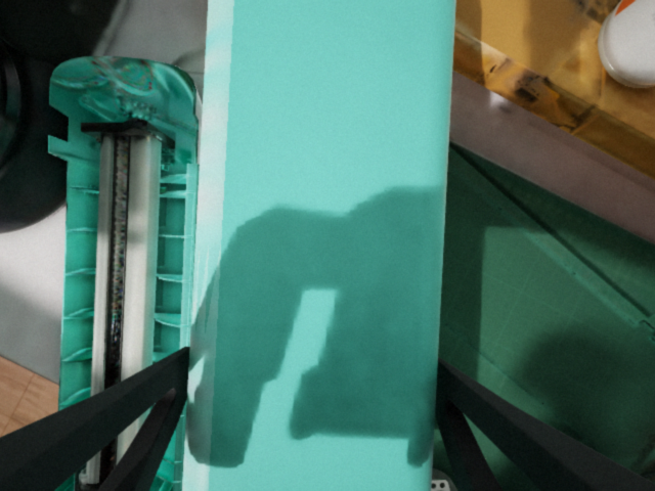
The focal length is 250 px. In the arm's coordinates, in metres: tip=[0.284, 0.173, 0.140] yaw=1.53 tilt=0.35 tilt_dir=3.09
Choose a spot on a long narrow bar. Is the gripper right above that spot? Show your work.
Long narrow bar: pixel (132, 350)
Spot straight below the gripper: (313, 303)
Error right in the image ≈ -0.129 m
Error up in the image ≈ -0.034 m
Image right, in the arm's axes = (cos(yaw), sin(yaw)) = (cos(1.53), sin(1.53)) = (0.041, 0.999)
Image up, in the arm's axes = (-sin(yaw), cos(yaw)) = (-0.999, 0.041)
Move = error right × image right + error up × image up = -0.129 × (0.041, 0.999) + (-0.034) × (-0.999, 0.041) = (0.029, -0.130) m
New position = tip + move = (0.284, 0.173) + (0.029, -0.130) = (0.313, 0.043) m
Distance to move = √(0.029² + (-0.130)²) = 0.133 m
Lined up (within 0.02 m)? 0.133 ≥ 0.02, so no
